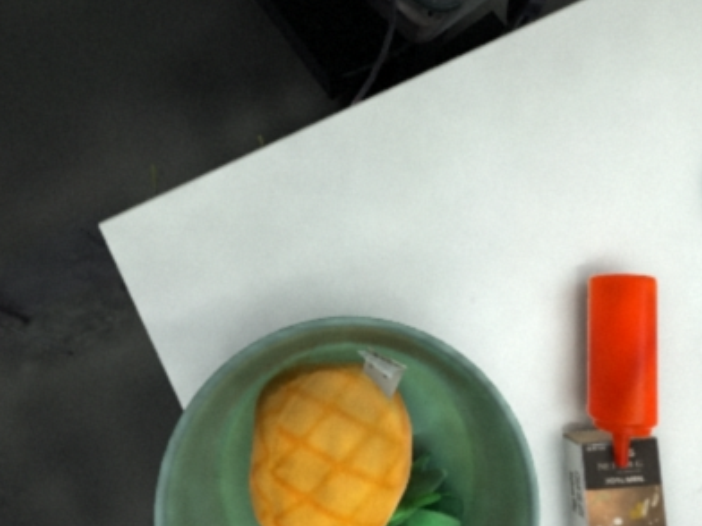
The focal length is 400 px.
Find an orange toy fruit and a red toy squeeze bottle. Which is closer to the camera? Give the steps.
Orange toy fruit: pixel (314, 509), depth ≈ 17.2 cm
Red toy squeeze bottle: pixel (624, 297), depth ≈ 23.7 cm
Compare the depths: 17.2 < 23.7
Closer: orange toy fruit
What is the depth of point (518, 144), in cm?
27.5
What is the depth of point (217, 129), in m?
1.053
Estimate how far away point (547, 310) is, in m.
0.269
